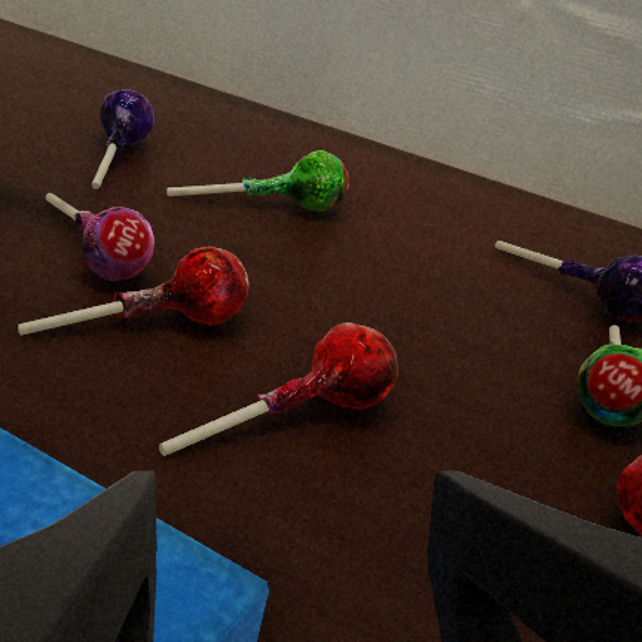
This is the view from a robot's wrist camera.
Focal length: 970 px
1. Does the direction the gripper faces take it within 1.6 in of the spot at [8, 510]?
no
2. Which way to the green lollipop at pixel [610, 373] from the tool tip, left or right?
That's right.
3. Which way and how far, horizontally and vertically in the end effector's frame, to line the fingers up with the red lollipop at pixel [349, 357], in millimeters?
You'd move 30 mm right and 44 mm down.
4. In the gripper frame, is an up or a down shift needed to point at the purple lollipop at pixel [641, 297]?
The gripper should go down.
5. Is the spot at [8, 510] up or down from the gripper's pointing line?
Move down.
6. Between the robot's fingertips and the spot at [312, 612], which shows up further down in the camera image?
The spot at [312, 612] is further down in the camera image.
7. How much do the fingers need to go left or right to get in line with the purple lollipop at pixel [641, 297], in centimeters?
15.1 cm right, approximately.
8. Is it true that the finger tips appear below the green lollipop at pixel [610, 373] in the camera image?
Yes.
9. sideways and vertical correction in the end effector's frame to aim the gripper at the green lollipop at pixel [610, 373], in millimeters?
Shift 113 mm right and 56 mm down.
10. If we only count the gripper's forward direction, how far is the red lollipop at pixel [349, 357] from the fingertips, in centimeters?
That'd be 15.2 cm.
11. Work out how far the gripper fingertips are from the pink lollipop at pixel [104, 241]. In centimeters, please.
I'd put it at 21.9 cm.
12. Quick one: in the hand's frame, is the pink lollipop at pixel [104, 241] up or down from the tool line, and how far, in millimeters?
The gripper should go 27 mm down.
